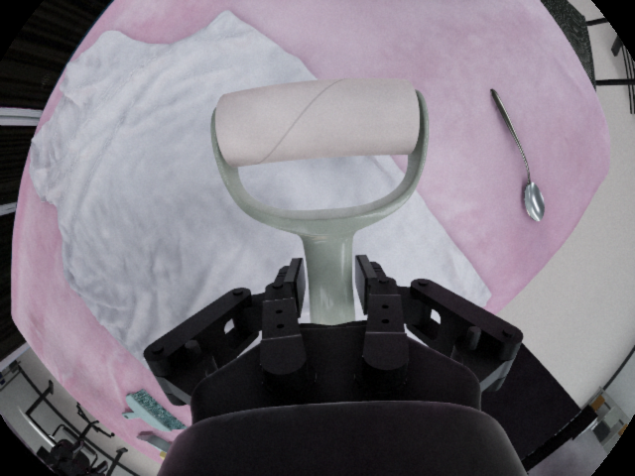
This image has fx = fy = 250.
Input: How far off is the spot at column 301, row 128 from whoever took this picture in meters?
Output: 0.109
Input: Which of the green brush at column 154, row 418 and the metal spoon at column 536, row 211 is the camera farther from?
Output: green brush
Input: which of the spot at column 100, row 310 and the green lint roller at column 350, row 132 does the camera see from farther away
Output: spot at column 100, row 310
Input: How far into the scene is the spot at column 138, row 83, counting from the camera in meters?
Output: 0.184
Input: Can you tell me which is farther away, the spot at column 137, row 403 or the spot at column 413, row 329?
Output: spot at column 137, row 403
